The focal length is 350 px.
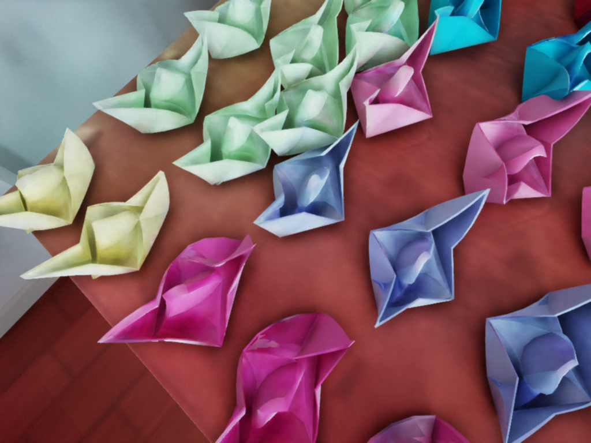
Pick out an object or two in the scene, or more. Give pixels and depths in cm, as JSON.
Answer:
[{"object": "yellow paper boat", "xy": [115, 232], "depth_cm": 18.0}, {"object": "green paper boat", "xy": [162, 94], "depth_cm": 20.5}, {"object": "periwinkle blue paper boat", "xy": [399, 264], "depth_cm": 15.9}, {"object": "magenta paper boat", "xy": [291, 358], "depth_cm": 14.6}, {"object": "pink paper boat", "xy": [519, 166], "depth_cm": 16.4}]

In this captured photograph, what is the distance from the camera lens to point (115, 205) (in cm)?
19.2

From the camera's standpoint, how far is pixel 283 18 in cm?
24.8

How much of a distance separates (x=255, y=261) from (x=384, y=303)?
73mm

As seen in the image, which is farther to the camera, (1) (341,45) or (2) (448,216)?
(1) (341,45)

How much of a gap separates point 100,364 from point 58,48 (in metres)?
0.789

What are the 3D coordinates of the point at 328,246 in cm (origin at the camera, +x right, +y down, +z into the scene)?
(1.7, 1.3, 18.4)

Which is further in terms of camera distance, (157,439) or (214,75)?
(157,439)

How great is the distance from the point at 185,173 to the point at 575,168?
21.2 centimetres

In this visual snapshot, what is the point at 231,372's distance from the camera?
0.167 metres

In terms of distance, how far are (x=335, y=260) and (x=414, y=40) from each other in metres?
0.141

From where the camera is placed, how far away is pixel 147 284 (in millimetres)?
188

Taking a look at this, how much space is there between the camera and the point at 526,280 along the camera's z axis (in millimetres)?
166

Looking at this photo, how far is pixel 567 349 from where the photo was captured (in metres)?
0.132

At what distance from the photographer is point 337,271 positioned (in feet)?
0.585

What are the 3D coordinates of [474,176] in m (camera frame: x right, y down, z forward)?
(0.089, -0.022, 0.176)

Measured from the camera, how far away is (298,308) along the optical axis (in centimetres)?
17.4

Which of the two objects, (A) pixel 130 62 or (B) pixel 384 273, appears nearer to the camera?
(B) pixel 384 273
